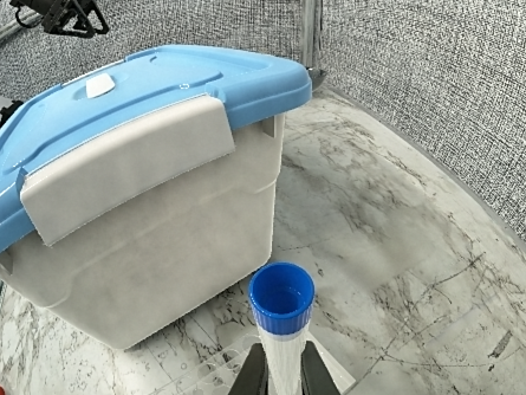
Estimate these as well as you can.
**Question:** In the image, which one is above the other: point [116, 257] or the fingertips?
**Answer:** point [116, 257]

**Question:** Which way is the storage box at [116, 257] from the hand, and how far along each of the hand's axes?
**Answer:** 97 mm left, then 10 mm up, then 50 mm forward

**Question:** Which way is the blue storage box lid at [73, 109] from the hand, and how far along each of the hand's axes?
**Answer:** 143 mm left, then 98 mm up, then 94 mm forward

